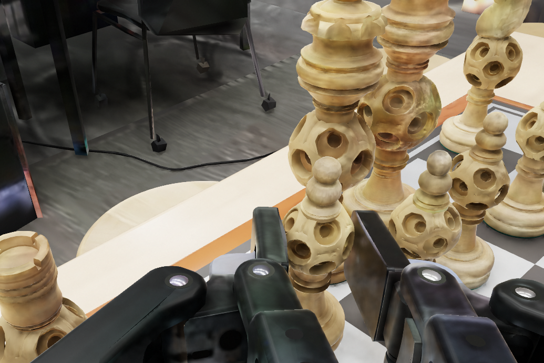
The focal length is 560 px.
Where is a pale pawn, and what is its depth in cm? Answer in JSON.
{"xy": [437, 229], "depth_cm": 16.9}
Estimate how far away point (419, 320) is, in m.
0.11
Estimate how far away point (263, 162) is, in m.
0.34
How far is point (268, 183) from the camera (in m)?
0.32
